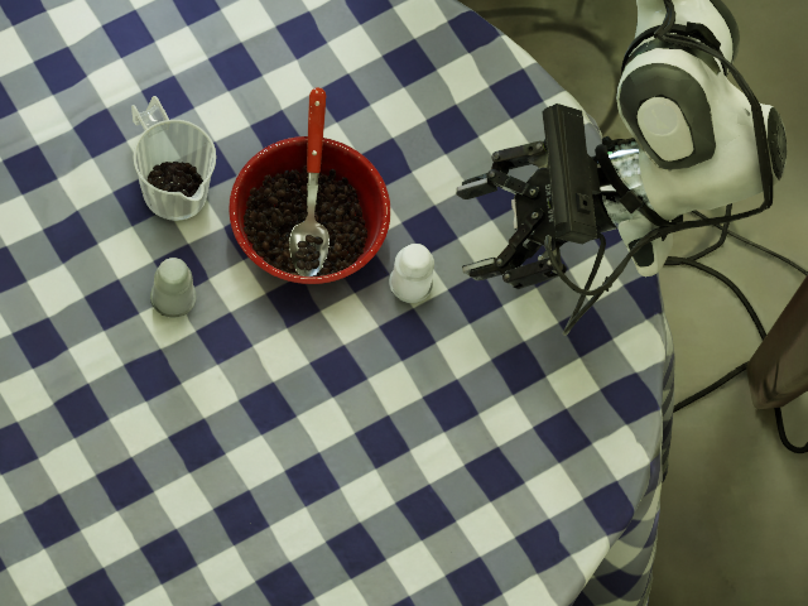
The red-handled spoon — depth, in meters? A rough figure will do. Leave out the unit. 3.1
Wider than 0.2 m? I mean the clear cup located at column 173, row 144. No
